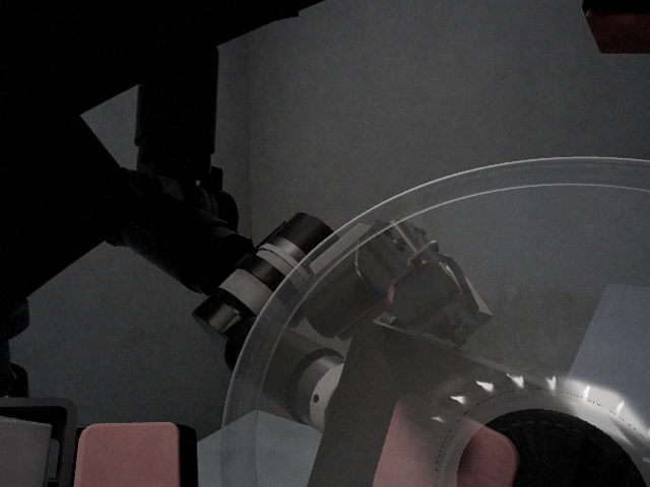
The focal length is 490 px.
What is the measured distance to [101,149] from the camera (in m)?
0.017

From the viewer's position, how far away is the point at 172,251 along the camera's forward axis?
1.556 ft

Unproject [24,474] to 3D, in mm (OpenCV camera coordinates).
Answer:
(-59, 46, 97)

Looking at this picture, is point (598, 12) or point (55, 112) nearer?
point (55, 112)

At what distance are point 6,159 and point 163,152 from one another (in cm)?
64.0

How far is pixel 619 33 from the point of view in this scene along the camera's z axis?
0.132 metres

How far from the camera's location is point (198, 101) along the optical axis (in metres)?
0.650

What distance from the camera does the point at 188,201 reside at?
2.063ft

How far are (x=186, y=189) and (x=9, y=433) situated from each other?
0.560 meters

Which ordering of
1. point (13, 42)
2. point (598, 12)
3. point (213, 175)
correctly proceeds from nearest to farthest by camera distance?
1. point (13, 42)
2. point (598, 12)
3. point (213, 175)

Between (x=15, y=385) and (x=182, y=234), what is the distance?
184 millimetres

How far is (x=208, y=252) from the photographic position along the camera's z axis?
453mm

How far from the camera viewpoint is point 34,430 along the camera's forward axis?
0.103 metres

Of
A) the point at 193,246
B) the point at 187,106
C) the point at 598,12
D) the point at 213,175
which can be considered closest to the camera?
the point at 598,12

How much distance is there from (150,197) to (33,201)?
0.555 meters

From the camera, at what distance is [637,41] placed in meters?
0.132

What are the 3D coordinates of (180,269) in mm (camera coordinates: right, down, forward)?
(-139, 25, 473)

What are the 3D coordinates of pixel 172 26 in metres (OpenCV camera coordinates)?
(-0.007, -0.010, 0.022)

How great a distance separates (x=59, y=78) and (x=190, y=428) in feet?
0.364

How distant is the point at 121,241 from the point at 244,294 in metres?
0.272

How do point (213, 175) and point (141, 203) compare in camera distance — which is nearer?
point (141, 203)

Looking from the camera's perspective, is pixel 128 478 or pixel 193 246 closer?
pixel 128 478

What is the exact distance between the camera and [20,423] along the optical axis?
0.102 meters
